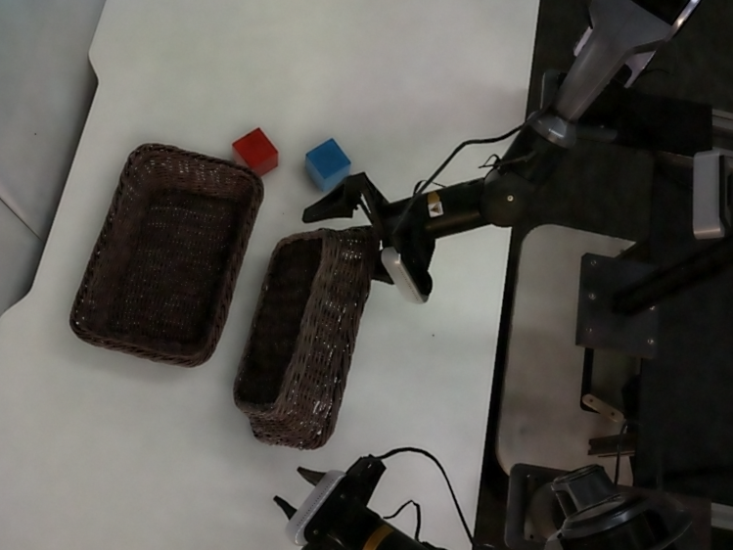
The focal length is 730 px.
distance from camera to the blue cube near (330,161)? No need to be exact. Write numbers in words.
One hundred seven centimetres
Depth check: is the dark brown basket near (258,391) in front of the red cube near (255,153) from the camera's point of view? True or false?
True
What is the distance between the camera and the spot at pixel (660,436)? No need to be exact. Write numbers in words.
One hundred four centimetres
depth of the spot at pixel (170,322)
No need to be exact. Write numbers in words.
One hundred one centimetres
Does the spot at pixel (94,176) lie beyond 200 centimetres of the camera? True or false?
False
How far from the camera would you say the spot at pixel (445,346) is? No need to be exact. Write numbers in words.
One hundred seven centimetres
